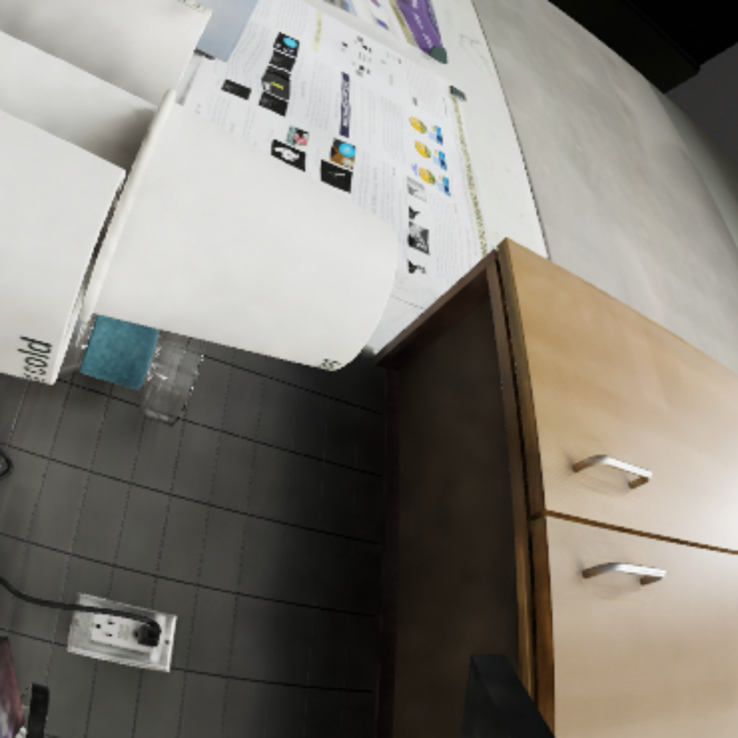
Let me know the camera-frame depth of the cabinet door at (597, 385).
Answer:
It's roughly 68.3 centimetres from the lens.
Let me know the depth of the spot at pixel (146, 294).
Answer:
It's roughly 17.0 centimetres from the lens.
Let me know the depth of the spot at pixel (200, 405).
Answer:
It's roughly 74.2 centimetres from the lens.
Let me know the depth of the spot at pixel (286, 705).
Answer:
It's roughly 62.2 centimetres from the lens.
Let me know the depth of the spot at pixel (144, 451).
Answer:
It's roughly 67.4 centimetres from the lens.
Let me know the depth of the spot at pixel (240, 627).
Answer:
It's roughly 63.9 centimetres from the lens.
